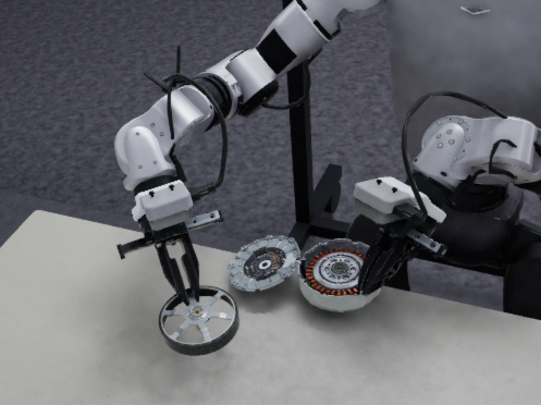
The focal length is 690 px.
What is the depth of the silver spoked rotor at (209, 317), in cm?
72.5
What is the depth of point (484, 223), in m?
0.94
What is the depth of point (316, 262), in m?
0.81
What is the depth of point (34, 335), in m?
0.83
